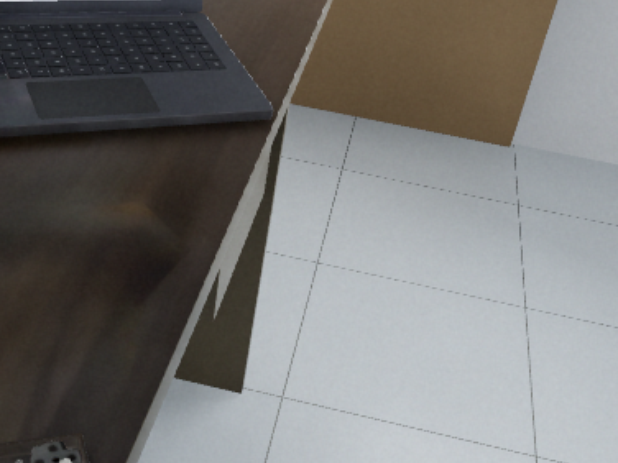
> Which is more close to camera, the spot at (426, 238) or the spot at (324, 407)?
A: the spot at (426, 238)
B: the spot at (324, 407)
B
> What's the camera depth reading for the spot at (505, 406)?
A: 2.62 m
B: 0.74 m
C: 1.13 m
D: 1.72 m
D
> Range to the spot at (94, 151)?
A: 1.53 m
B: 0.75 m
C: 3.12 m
B
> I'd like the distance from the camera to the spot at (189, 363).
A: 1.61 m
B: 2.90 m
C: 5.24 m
A
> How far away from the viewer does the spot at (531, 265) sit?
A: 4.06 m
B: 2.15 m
B
